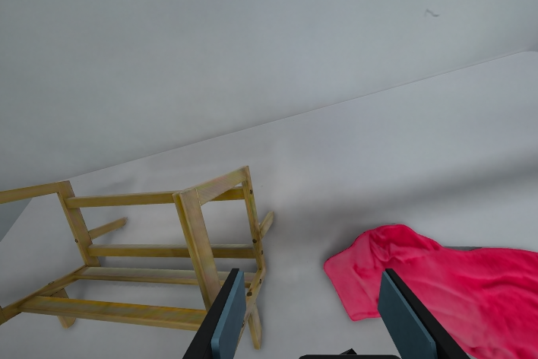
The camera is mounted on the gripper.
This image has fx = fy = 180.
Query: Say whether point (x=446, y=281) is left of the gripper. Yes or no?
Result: no
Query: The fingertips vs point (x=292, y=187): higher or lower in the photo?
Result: lower
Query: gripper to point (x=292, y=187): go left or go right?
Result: left
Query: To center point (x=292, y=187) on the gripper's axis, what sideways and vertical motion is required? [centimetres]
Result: left by 1 centimetre, then down by 2 centimetres
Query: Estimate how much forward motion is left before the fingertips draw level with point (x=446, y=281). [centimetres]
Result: 13 centimetres
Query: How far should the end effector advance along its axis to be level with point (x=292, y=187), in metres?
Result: 0.31 metres
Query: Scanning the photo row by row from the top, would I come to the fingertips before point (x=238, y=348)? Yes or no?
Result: yes
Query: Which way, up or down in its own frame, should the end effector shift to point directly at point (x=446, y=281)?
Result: down
